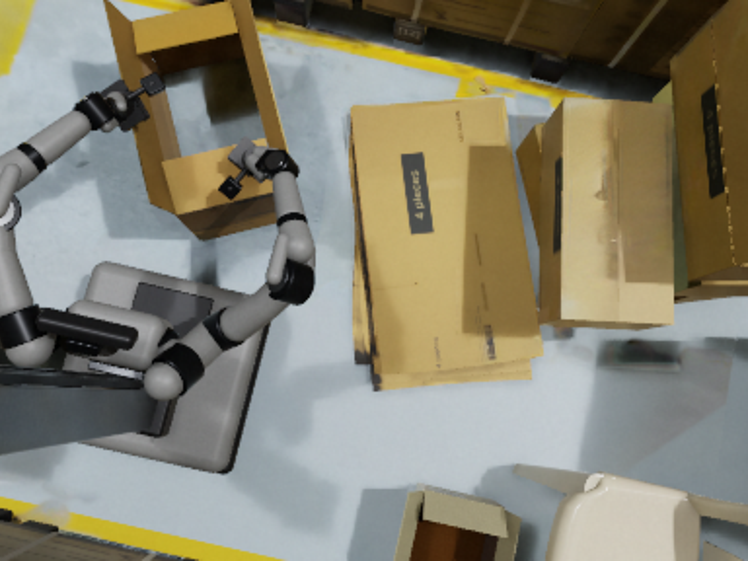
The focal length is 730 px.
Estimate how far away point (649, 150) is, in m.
1.796
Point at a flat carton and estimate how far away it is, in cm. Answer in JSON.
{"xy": [526, 361], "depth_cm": 214.9}
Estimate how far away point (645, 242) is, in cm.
175.8
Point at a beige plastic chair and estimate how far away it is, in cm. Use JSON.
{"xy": [620, 528], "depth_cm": 170.1}
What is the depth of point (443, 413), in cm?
213.3
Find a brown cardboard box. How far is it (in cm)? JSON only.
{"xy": [624, 184], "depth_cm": 177.6}
